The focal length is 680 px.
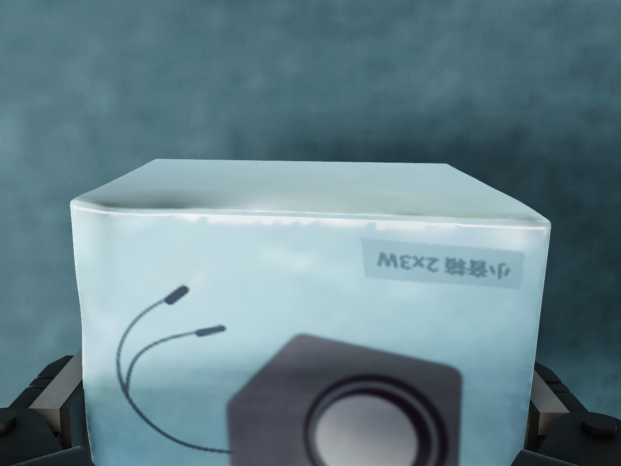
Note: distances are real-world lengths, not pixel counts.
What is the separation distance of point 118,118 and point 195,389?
147mm

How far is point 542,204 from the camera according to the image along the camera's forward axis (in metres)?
0.246

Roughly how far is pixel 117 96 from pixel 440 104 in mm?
113

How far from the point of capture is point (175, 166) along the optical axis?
16.0cm

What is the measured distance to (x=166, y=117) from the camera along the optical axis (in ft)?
0.779

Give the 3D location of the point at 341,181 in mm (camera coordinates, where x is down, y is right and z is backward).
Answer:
(-11, 6, -140)

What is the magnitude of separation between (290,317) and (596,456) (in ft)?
0.162

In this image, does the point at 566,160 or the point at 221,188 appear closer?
the point at 221,188

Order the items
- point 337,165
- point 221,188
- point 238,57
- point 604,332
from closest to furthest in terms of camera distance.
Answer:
point 221,188 → point 337,165 → point 238,57 → point 604,332

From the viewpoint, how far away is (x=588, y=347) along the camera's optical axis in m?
0.258

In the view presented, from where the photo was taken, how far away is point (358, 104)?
23.7cm

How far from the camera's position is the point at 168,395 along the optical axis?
0.115 m

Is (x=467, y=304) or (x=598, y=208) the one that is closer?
(x=467, y=304)

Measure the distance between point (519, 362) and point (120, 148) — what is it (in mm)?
173

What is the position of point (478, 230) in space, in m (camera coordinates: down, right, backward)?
(0.000, 0.026, -0.105)

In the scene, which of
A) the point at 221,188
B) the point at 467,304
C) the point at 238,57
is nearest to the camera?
the point at 467,304

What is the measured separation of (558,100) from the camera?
0.781 ft

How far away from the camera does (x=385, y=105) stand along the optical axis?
0.238 metres

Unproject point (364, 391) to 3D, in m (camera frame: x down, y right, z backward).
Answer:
(0.026, 0.009, -0.112)

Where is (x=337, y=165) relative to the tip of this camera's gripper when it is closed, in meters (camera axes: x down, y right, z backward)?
(-0.048, 0.009, -0.018)

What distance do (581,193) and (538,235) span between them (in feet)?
0.510

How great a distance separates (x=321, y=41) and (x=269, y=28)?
18mm

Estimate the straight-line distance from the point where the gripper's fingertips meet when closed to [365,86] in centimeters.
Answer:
12.0

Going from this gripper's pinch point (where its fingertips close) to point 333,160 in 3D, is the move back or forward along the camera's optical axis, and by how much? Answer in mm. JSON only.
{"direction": "forward", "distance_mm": 91}

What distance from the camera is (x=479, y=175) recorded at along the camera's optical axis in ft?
0.798

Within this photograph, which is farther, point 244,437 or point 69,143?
point 69,143

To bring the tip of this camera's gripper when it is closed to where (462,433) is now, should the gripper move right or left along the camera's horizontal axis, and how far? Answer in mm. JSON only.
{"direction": "right", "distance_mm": 27}
